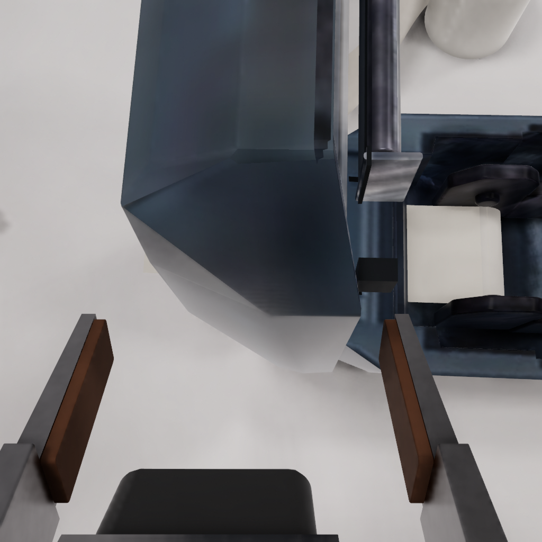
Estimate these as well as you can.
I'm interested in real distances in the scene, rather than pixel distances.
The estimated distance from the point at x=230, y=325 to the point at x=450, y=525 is 0.087m.
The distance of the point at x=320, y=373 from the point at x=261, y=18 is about 0.300m.
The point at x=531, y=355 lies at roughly 0.291m from the camera.
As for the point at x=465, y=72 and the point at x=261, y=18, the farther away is the point at x=465, y=72.
